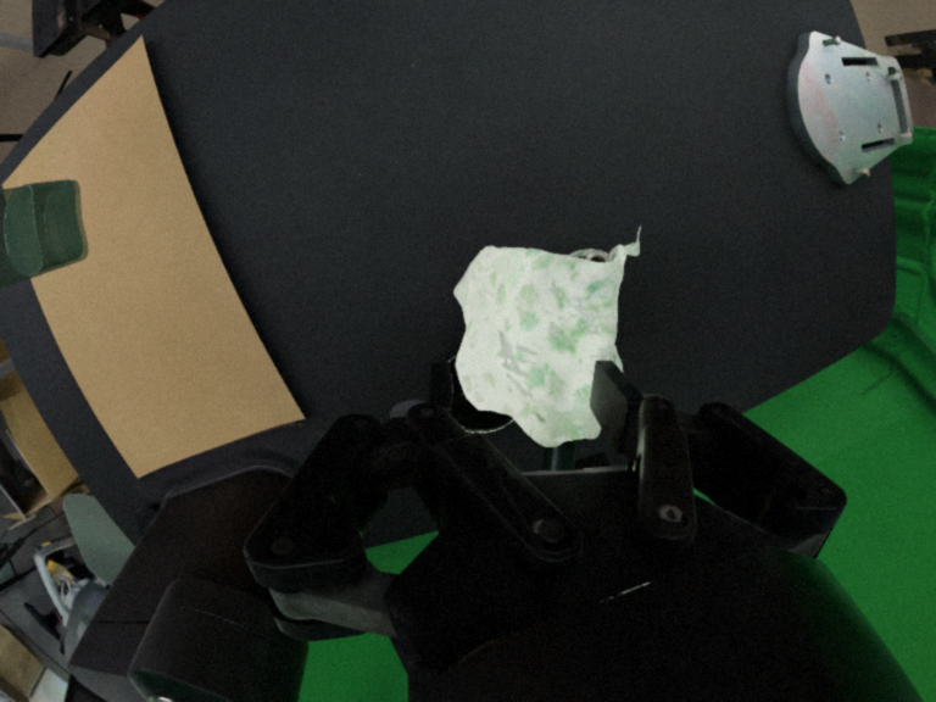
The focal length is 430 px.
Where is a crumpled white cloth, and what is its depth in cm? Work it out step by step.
Pixel: (546, 386)
Opposite edges: (546, 251), (553, 447)
Size in pixels = sqrt((553 - 546)^2 + (447 - 251)^2) = 196 px
True size: about 11.1 cm
Depth = focal length * true size / size in pixels = 430 * 11.1 / 196 = 24.4 cm
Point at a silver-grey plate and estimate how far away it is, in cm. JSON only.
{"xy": [847, 112], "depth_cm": 30.8}
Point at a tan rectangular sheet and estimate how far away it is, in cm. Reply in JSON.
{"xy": [135, 340], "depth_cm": 38.5}
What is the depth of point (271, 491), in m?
0.41
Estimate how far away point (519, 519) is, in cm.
7.3
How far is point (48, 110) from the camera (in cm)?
26.9
